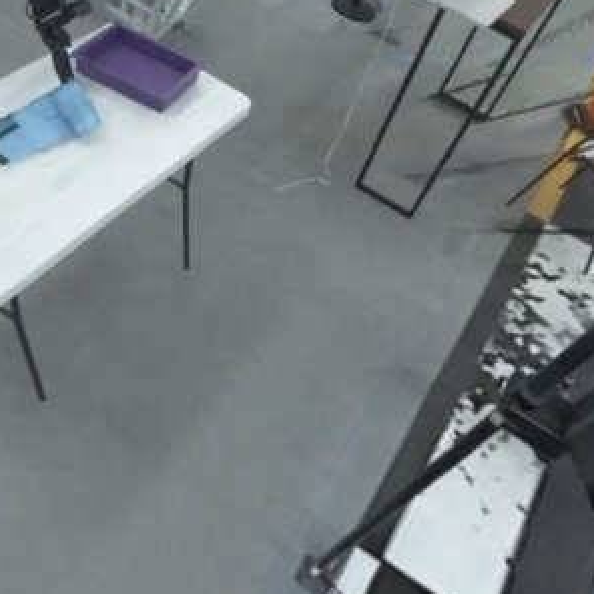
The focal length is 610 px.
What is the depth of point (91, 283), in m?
2.475
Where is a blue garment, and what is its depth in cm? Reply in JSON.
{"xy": [39, 133], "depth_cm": 175.2}
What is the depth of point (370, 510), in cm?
217.8
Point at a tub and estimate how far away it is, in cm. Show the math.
Location: (137, 59)
Endpoints: (88, 41), (186, 90)
Size in the image = √((186 - 88)² + (90 - 41)²) = 110 px
True size ≈ 34.5 cm
Depth = focal length · true size / size in the image = 610 · 34.5 / 110 = 191.3 cm
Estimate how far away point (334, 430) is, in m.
2.329
